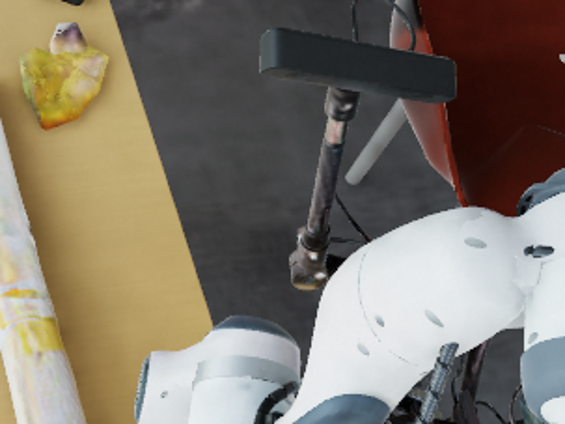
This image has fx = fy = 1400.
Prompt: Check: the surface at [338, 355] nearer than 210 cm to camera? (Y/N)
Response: Y

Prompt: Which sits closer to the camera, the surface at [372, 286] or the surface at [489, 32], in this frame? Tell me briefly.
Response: The surface at [372, 286].

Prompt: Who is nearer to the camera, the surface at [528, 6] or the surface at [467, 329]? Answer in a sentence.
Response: The surface at [467, 329] is closest.

